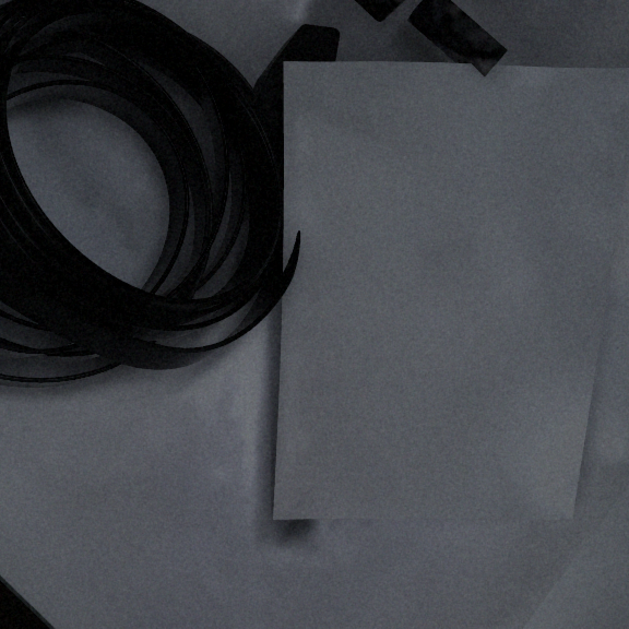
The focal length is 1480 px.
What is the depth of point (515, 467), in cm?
87.2
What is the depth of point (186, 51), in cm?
80.4
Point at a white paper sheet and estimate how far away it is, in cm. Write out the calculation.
Pixel: (501, 168)
Edge pixels: (454, 518), (464, 63)
Span in the image = sqrt((464 - 454)^2 + (518 - 63)^2) = 455 px
Physical span: about 26.5 cm
Distance = focal length * physical span / span in the image = 1480 * 26.5 / 455 = 86.2 cm
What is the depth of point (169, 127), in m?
0.830
